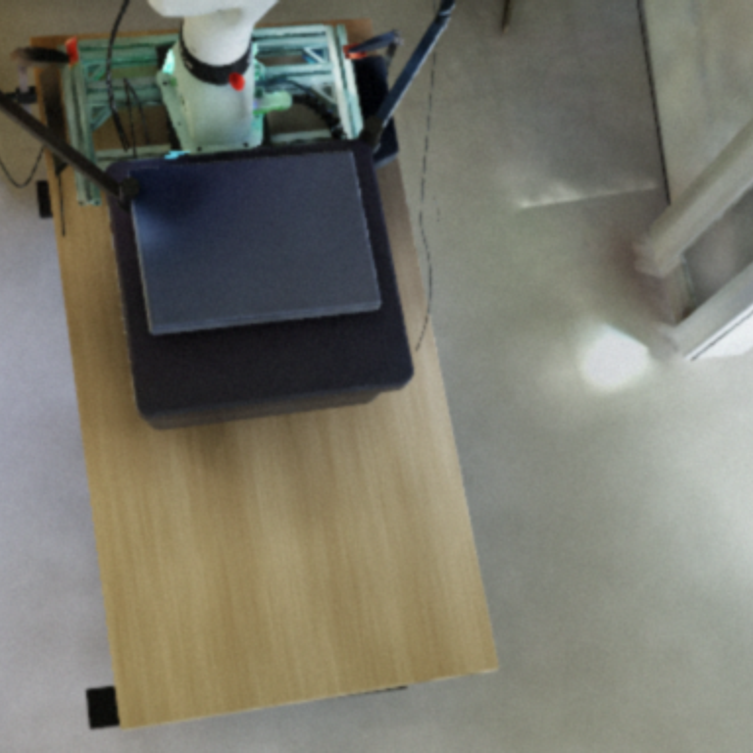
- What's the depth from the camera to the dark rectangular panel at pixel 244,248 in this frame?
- Estimated at 2.37 metres.
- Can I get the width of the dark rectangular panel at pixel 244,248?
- Around 0.36 metres across.
